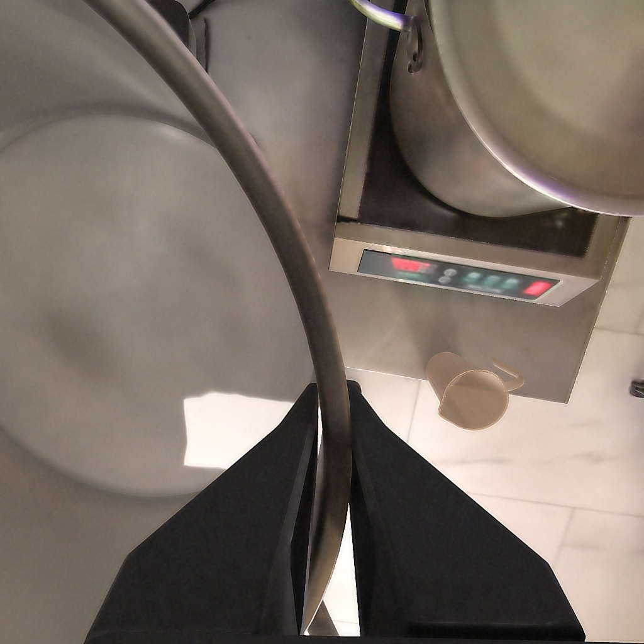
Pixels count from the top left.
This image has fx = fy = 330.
[request] From this vantage point, how far off is the spot at pixel (x=529, y=174)? I need it in centimeters.
[reply] 20.1 cm
[request] Hey, which is nearer the camera, the beige plastic measuring jug at (x=451, y=380) or the spot at pixel (x=383, y=445)?
[reply] The spot at pixel (x=383, y=445)
[request] Estimate the camera's range to the spot at pixel (x=350, y=161). I need it in centimeters.
[reply] 40.8 cm
[request] Compute the depth of the spot at pixel (x=371, y=168) in camera coordinates. I need it in centimeters.
[reply] 40.9 cm
[request] Tell me the distance between the camera and the spot at pixel (x=383, y=39). I need it in centimeters.
[reply] 38.1 cm
[request] What's the z-distance of the spot at pixel (x=397, y=143) from the camera? I need it in centimeters.
[reply] 39.3 cm
[request] Let me know the depth of the spot at pixel (x=412, y=171). I need it in centimeters.
[reply] 39.9 cm
